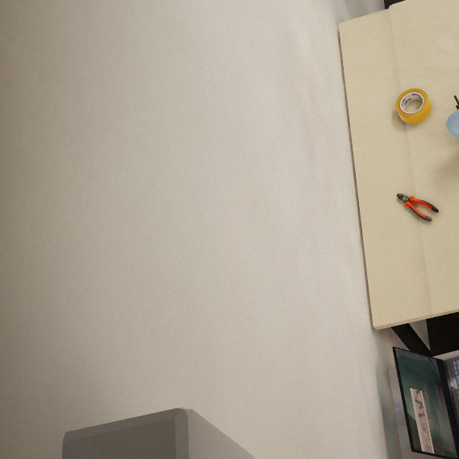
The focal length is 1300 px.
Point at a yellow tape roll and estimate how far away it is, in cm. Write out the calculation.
Pixel: (420, 112)
Endpoints: (404, 91), (422, 120)
Span in the image = √((422 - 404)² + (120 - 91)²) = 34 px
True span ≈ 11.8 cm
Distance from the camera = focal length · true span / span in the image = 1300 · 11.8 / 34 = 451.2 cm
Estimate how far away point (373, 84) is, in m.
4.398
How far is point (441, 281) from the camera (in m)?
3.939
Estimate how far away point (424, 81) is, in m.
4.320
